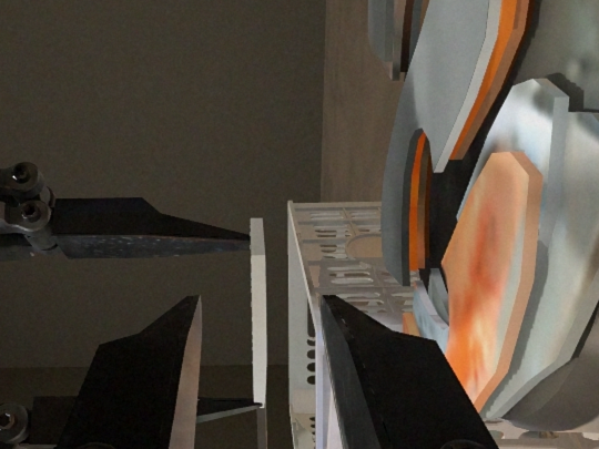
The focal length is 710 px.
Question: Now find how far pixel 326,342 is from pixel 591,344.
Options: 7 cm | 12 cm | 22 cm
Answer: 7 cm

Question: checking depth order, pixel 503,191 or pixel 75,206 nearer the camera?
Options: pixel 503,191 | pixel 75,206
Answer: pixel 503,191

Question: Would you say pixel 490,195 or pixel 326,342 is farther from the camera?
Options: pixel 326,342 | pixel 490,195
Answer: pixel 490,195

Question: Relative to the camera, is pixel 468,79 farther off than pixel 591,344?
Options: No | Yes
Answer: Yes

